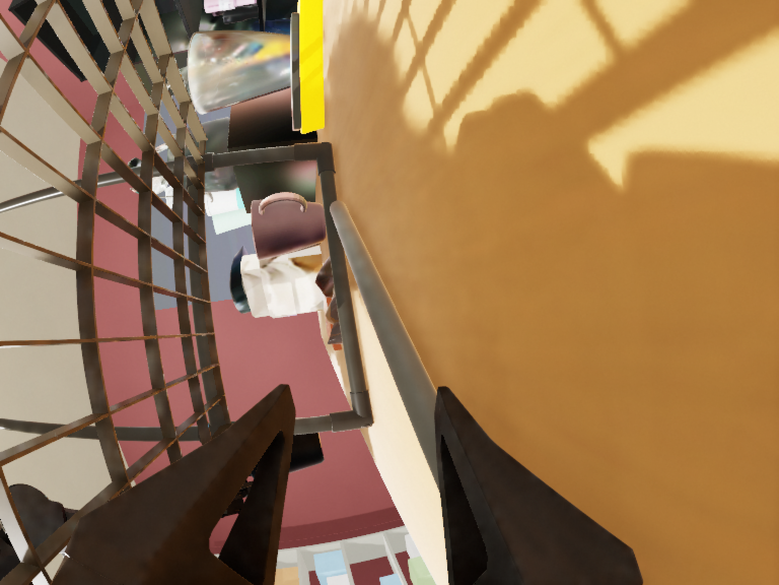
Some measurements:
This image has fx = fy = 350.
Please state the horizontal and vertical adjustment that aligns the gripper's axis with the yellow rectangular block located at (313,92).
Answer: 0.077 m to the left, 0.112 m up
What is the two-direction offset between the gripper axis and pixel (113,85)?
Answer: 0.113 m to the left, 0.113 m up
Test item: indicate whether the mauve mug is located left or right of the gripper.
Answer: Left
How far is pixel (301,120) from the fingertips, broken down into sideways, up-down and forward-back?
Answer: 0.091 m to the left, 0.080 m up, 0.325 m forward
distance left right from fingers to the dark grey bar?
Answer: 0.012 m to the right
